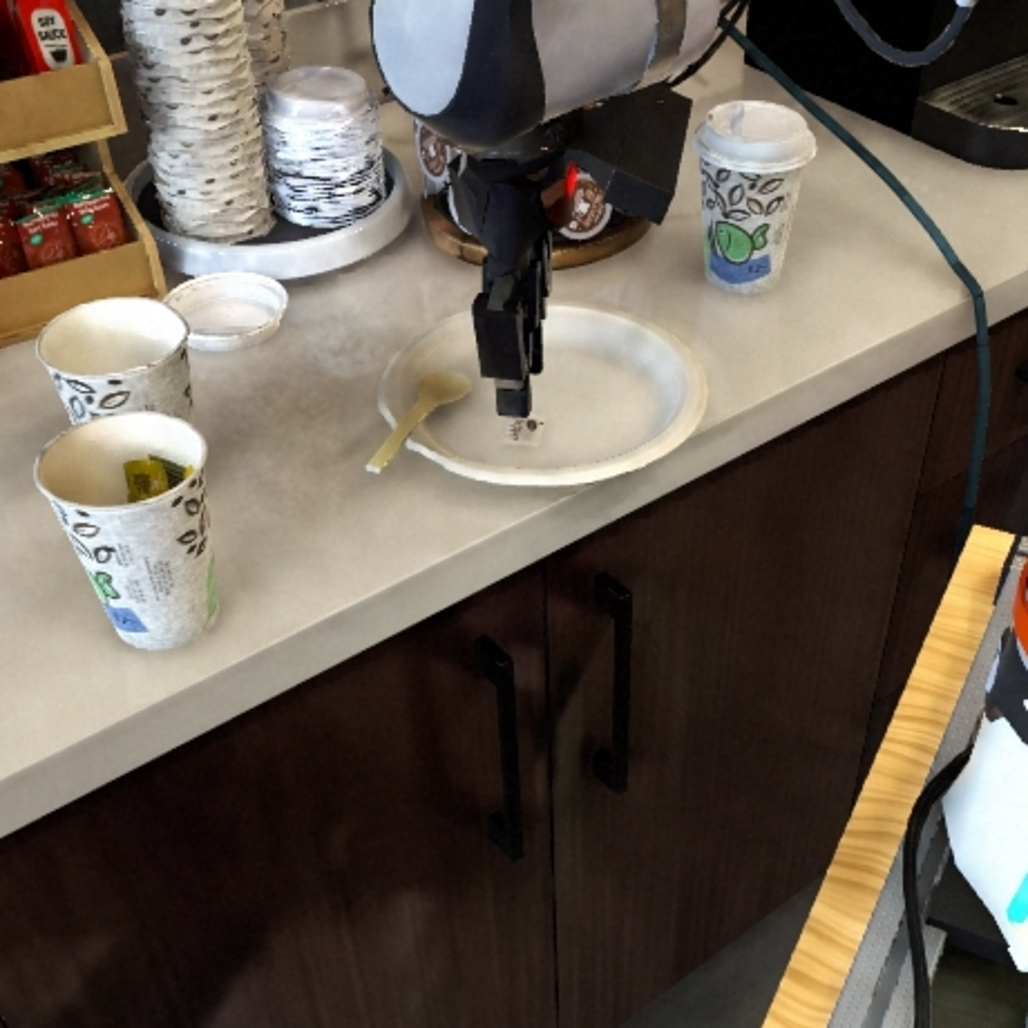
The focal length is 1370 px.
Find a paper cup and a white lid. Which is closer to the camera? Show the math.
Paper cup: pixel (168, 553), depth ≈ 73.1 cm
White lid: pixel (244, 316), depth ≈ 104.2 cm
Compare the depths: 73.1 < 104.2
Answer: paper cup
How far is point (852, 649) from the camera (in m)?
1.32
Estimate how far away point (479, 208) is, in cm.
79.5
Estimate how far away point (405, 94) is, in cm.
62.9
